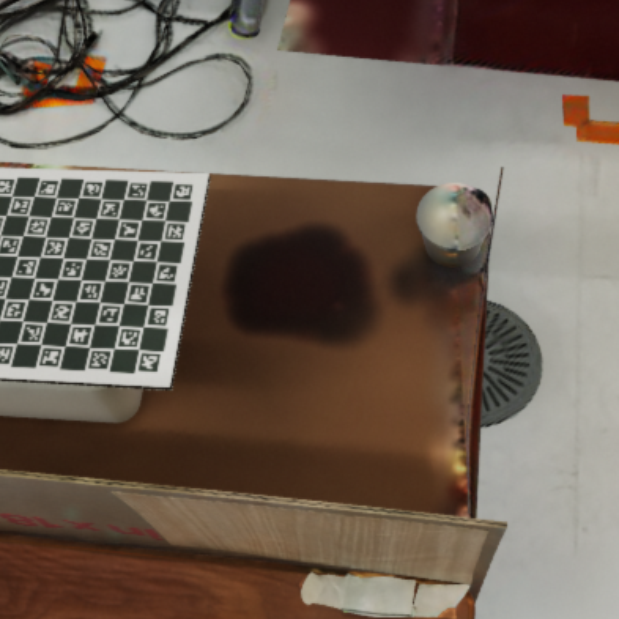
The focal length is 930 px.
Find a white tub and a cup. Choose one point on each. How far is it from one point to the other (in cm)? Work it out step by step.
White tub: at (100, 410), depth ~ 81.6 cm
Cup: at (457, 230), depth ~ 85.0 cm
Difference in the image plane ~ 35.6 cm
Depth difference = 85.0 - 81.6 = 3.4 cm
Total distance = sqrt(difference in the image plane**2 + depth difference**2) = sqrt(35.6**2 + 3.4**2) = 35.8 cm
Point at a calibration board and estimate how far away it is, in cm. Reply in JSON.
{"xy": [104, 263], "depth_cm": 76.9}
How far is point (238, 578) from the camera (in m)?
0.663
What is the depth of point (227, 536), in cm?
62.8
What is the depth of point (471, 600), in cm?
64.6
